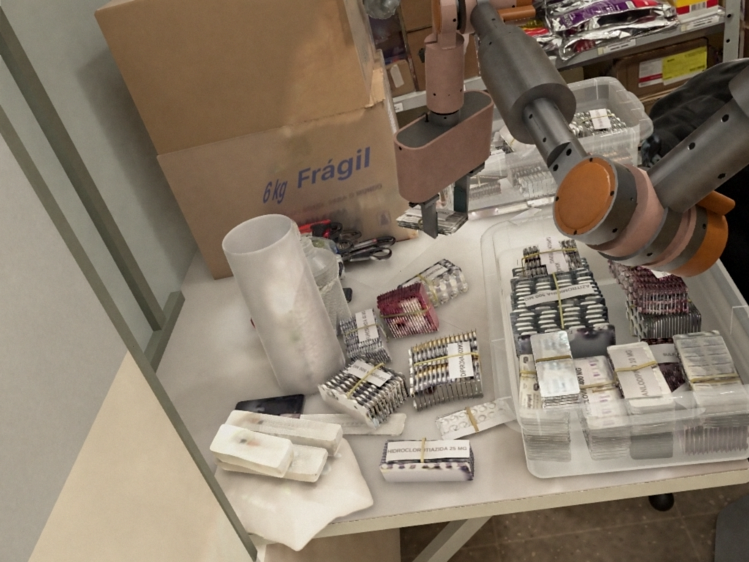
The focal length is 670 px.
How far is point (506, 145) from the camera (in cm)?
127.4
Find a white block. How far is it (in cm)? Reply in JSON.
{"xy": [232, 451], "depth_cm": 74.3}
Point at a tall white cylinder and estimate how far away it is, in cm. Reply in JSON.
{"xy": [287, 346], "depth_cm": 85.7}
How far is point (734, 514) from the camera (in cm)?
141.2
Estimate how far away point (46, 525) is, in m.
0.413
